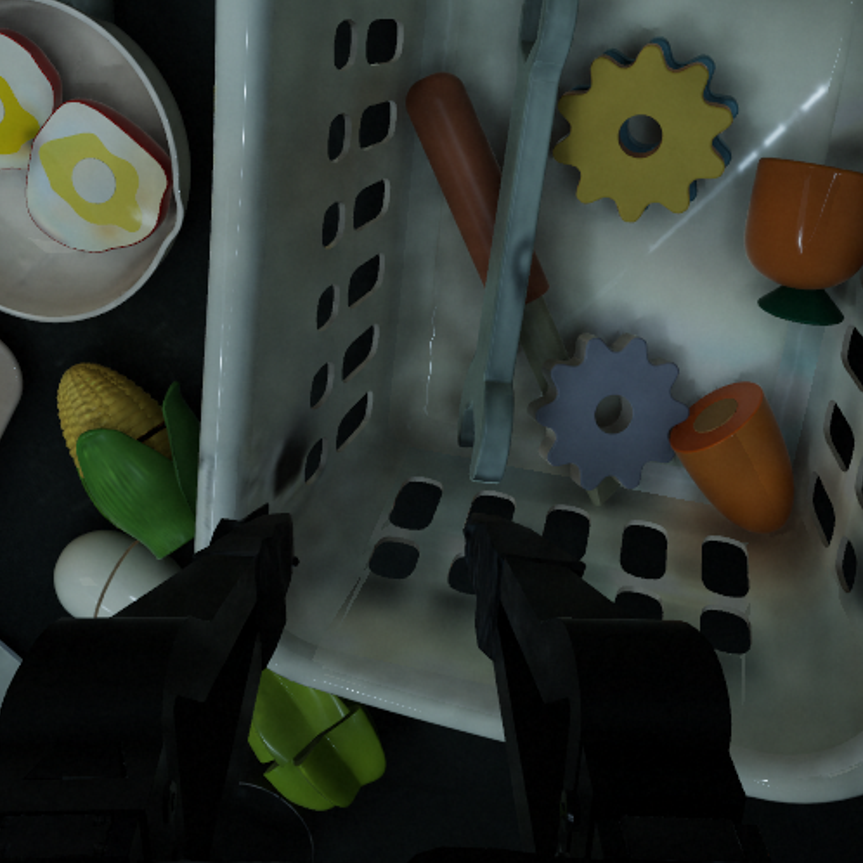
**What does the arm have to do, in the gripper's frame, to bring its fingertips to the halved toy food at pixel x=115, y=193? Roughly is fine.**
Left: 9 cm, up: 3 cm, forward: 17 cm

**Say whether the orange toy at pixel x=834, y=210 is left of the gripper.**
No

**Estimate how much forward motion is left before the fingertips draw even with the yellow ring toy at pixel x=661, y=82. Roughly is fine.**
Around 13 cm

**What up/down adjustment of the end effector, in its own frame, centers it on the yellow ring toy at pixel x=661, y=82? Roughly is fine.**
Up: 8 cm

